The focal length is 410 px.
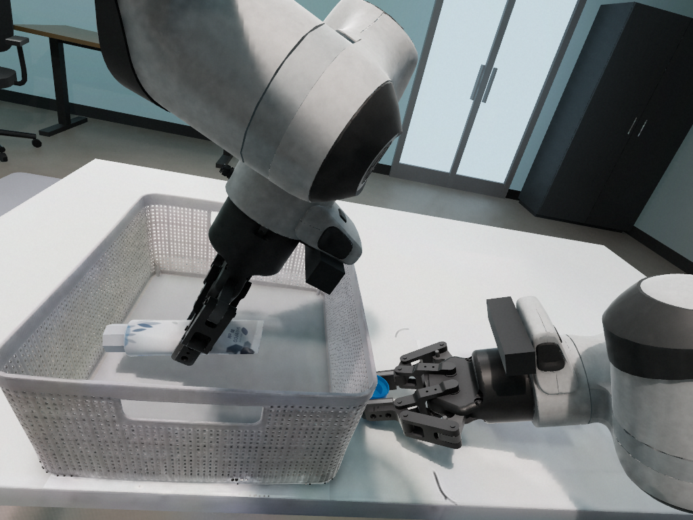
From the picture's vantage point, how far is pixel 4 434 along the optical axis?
362 mm

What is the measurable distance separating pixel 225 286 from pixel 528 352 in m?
0.268

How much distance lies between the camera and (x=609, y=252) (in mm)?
1144

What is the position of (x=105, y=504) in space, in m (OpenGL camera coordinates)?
(-0.202, -0.204, -0.347)

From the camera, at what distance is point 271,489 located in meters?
0.369

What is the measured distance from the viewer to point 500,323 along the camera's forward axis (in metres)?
0.402

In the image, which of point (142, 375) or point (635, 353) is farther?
point (142, 375)

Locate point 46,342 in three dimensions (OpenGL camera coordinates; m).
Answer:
(-0.249, -0.068, -0.344)

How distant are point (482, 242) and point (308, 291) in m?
0.538

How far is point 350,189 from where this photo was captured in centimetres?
25.1

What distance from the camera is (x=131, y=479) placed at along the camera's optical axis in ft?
1.146

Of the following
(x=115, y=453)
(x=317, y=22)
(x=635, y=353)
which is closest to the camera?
(x=317, y=22)

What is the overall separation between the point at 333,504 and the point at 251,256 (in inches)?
9.31

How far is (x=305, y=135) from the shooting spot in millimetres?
218

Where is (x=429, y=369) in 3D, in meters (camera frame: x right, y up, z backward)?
(0.091, -0.120, -0.455)

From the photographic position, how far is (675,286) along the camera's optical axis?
11.39 inches

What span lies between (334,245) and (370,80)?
6.43 inches

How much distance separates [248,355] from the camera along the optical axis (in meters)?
0.503

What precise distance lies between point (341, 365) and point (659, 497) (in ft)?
0.942

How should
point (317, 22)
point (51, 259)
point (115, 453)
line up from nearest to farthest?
point (317, 22) < point (115, 453) < point (51, 259)

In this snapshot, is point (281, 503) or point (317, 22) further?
point (281, 503)

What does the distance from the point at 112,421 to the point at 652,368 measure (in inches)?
15.13

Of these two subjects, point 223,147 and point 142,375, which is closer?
point 223,147
